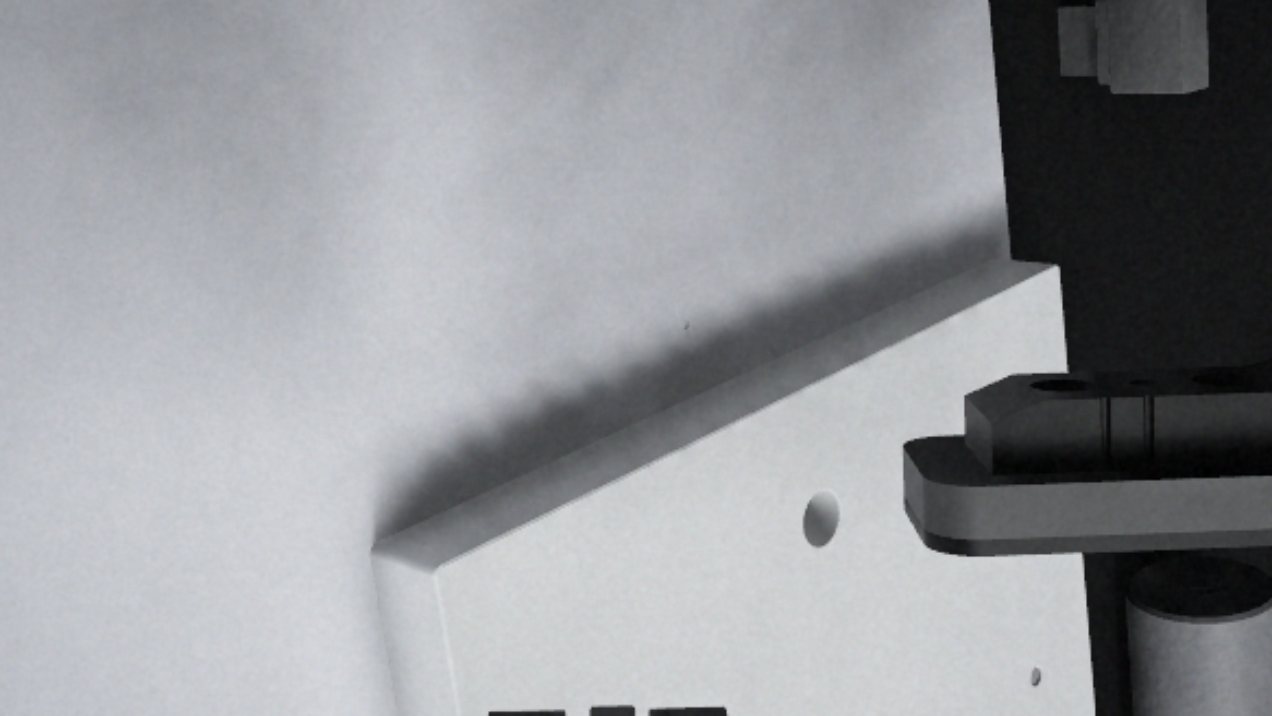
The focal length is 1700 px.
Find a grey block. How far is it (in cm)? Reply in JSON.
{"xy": [1157, 53], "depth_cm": 33.2}
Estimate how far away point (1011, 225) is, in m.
0.341
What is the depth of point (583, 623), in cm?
23.4
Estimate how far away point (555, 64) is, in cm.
24.3
